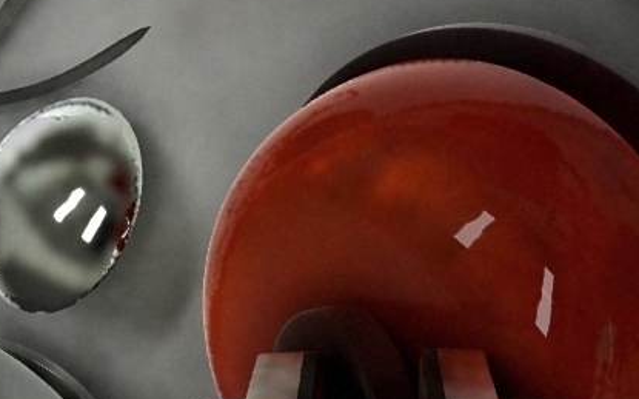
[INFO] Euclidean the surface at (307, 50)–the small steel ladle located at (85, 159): 3.9 cm
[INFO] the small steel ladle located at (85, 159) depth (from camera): 17.3 cm
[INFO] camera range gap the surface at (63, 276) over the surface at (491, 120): 5.7 cm
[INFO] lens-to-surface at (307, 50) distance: 17.2 cm
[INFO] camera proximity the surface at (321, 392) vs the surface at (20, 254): the surface at (321, 392)
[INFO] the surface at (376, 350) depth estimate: 11.1 cm
